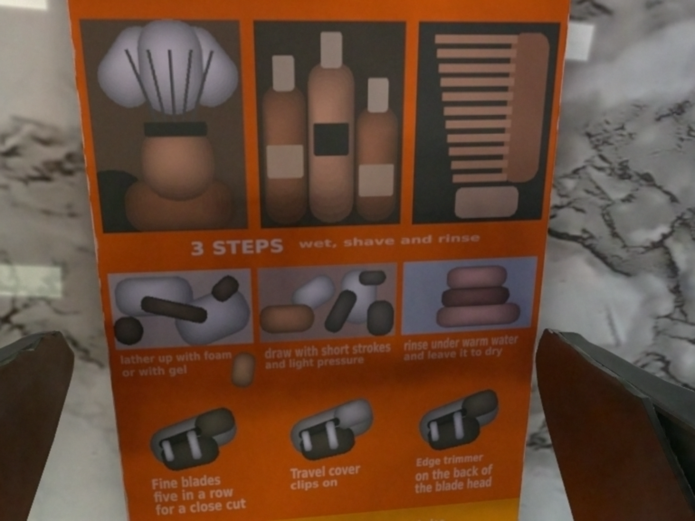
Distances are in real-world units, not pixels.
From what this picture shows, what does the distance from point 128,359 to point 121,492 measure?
0.059 metres

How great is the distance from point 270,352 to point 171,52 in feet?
0.217

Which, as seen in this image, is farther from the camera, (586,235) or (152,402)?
(586,235)

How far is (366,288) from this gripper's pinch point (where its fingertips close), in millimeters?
19

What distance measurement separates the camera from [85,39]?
0.128 m

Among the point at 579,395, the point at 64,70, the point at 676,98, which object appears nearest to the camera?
the point at 579,395

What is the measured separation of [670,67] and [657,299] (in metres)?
0.063

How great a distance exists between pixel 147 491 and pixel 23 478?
0.119 feet

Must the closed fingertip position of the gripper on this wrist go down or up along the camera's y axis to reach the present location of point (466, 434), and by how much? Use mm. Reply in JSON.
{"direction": "down", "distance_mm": 32}

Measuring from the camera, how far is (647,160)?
17.9 centimetres

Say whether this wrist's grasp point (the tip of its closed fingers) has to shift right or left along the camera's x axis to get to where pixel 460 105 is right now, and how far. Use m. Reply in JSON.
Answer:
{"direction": "right", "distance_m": 0.032}

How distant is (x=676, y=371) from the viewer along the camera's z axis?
0.202m

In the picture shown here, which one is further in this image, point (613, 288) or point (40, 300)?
point (613, 288)

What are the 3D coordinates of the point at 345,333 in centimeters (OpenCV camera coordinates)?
(-0.1, 1.6, 15.4)

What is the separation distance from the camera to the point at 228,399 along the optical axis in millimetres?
156

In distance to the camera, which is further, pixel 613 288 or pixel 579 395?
pixel 613 288

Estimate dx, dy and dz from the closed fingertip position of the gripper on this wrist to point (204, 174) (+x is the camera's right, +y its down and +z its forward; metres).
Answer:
(-0.020, -0.028, 0.001)

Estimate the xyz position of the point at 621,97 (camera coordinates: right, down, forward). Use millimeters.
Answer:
(69, -41, 173)

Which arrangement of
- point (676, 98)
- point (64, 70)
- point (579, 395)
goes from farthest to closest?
point (676, 98) → point (64, 70) → point (579, 395)

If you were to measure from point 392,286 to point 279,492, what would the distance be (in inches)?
2.29

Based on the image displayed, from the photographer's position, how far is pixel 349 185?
144mm

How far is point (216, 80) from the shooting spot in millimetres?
133

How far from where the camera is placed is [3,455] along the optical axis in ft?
0.402

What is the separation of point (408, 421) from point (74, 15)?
112mm

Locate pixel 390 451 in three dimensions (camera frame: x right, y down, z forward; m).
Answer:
(0.010, 0.046, 0.166)

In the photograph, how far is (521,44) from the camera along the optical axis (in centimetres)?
14.0

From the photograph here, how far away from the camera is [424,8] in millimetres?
135
